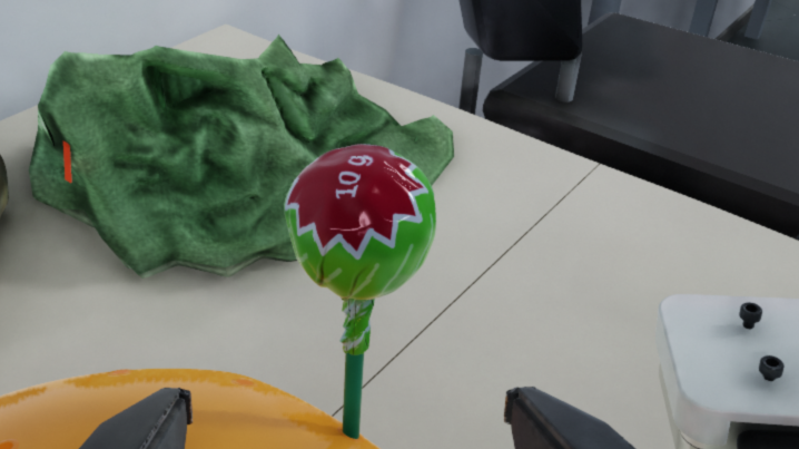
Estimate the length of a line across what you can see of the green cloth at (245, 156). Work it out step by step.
Physical size ≈ 32.5 cm
Edges: (29, 173), (452, 140)
Apparent size = √((452 - 29)² + (173 - 140)²) = 424 px
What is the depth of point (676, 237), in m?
0.572
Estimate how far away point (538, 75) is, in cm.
109.4
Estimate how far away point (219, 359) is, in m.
0.467
